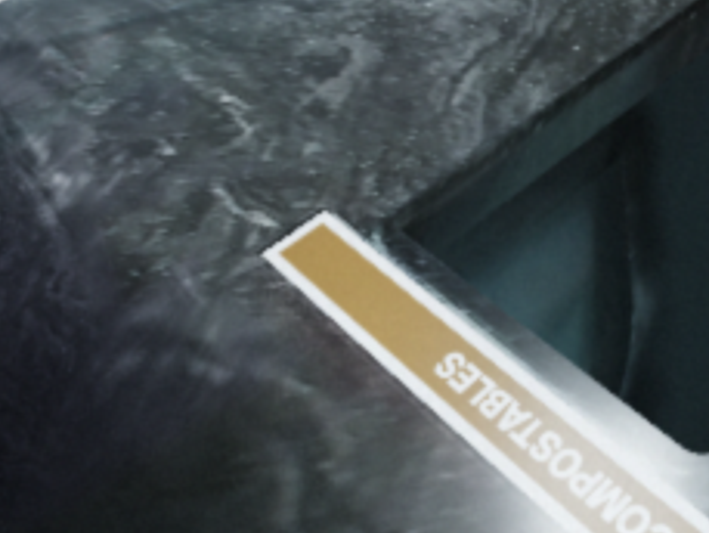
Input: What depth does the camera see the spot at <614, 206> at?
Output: 21.4 inches
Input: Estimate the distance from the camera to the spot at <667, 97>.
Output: 20.8 inches
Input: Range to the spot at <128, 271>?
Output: 12.9 inches
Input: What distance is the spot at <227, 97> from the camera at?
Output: 15.3 inches
